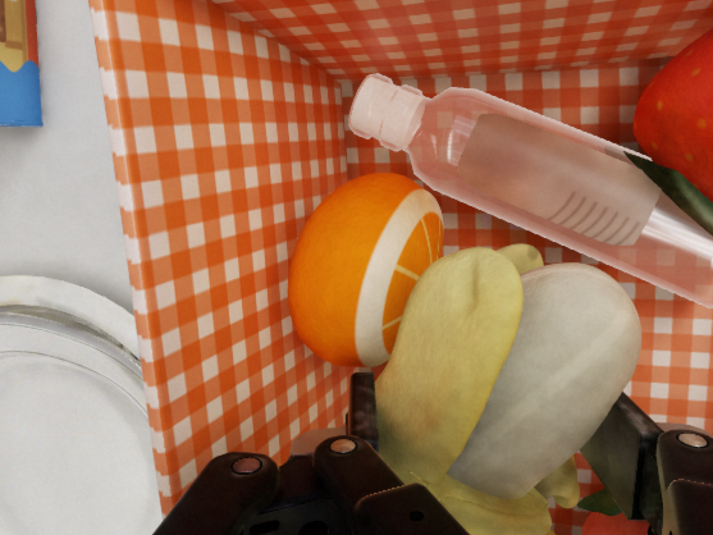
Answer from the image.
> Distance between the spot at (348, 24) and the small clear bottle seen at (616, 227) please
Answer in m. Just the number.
0.085
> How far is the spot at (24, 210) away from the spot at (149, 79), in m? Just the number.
0.163
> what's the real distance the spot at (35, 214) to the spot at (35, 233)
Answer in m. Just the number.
0.008
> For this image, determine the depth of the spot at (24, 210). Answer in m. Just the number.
0.247
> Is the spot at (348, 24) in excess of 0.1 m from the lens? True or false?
true
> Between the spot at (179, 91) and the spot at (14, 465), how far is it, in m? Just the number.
0.232
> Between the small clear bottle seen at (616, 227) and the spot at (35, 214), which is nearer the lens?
small clear bottle seen at (616, 227)
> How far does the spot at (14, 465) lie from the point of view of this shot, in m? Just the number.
0.275
